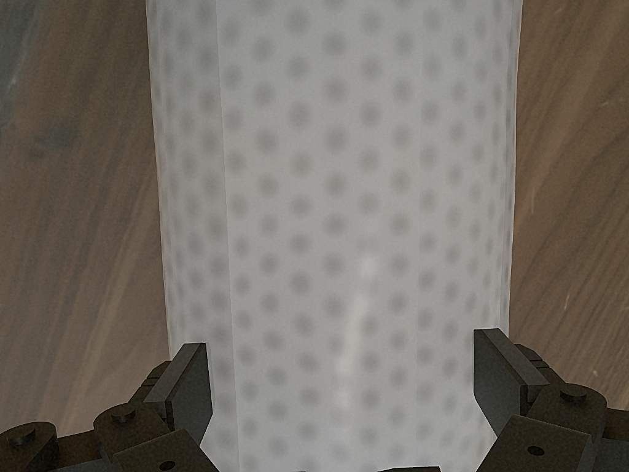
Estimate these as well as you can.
Find which of the spot at (0, 118) and the spot at (592, 444) lies farther from the camera.
spot at (0, 118)

Is the spot at (59, 423) more than 50 cm from where the picture was taken?
no

Please estimate how far the spot at (592, 444) lies from the spot at (0, 118). Report lengths in cm. Roughly is fine. Just the number.
25

Depth reading at the spot at (157, 220)? Report lengths in cm. Roughly is fine. Just the number.
24

Find the distance between the spot at (11, 305) and the camera. Report lengths in cm. Roughly is fine. Just the number.
24

